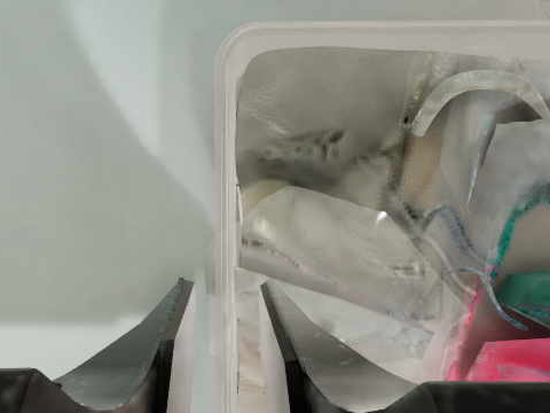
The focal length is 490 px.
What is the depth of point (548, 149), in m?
0.152
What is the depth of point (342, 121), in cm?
14.7
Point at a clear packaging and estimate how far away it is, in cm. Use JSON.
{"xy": [376, 109], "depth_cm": 14.7}
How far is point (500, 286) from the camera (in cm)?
16.1
